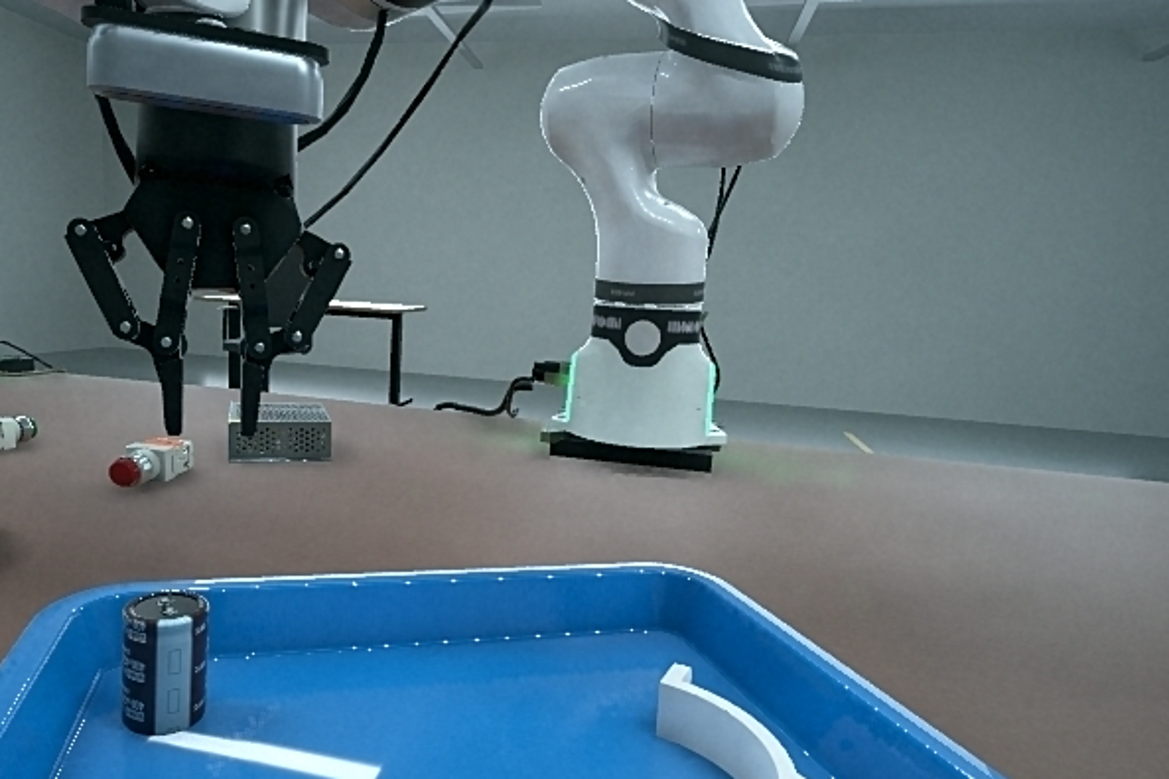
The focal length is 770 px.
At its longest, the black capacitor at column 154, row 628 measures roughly 5.4 cm.
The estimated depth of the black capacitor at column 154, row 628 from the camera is 28.6 cm.
